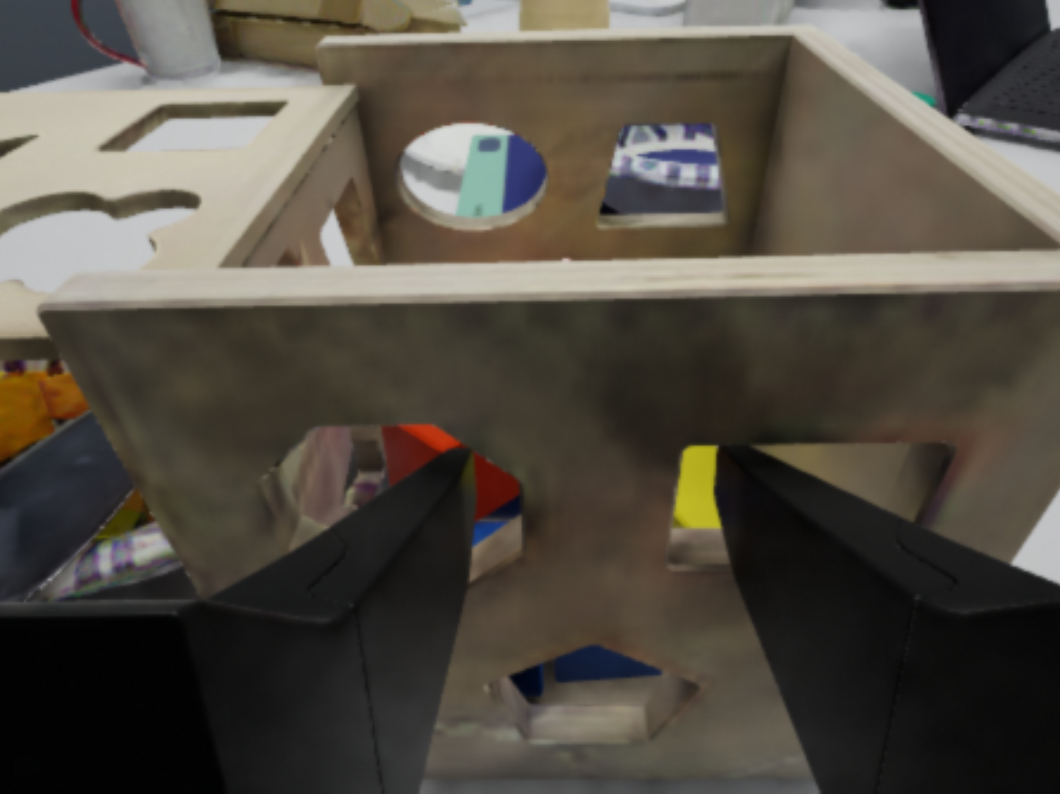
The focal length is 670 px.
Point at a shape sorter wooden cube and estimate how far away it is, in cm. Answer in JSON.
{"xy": [926, 318], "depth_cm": 8.1}
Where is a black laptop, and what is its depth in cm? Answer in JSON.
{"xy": [1025, 67], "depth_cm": 59.8}
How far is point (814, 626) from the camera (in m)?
0.077
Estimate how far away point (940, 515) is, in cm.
10.3
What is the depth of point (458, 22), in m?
0.683
